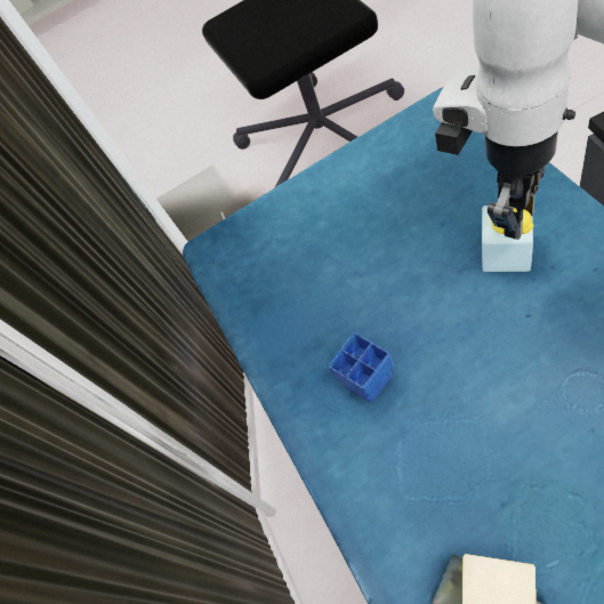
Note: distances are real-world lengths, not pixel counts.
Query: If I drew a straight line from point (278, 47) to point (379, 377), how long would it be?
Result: About 131.7 centimeters apart.
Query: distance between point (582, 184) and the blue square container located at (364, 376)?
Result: Estimated: 57.5 centimeters.
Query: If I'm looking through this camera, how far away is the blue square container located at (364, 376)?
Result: 80.3 centimeters from the camera.
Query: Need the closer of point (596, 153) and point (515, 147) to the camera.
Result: The nearer one is point (515, 147).
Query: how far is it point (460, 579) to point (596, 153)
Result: It's about 72.1 centimeters.
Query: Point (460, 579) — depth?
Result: Its depth is about 62.0 centimeters.
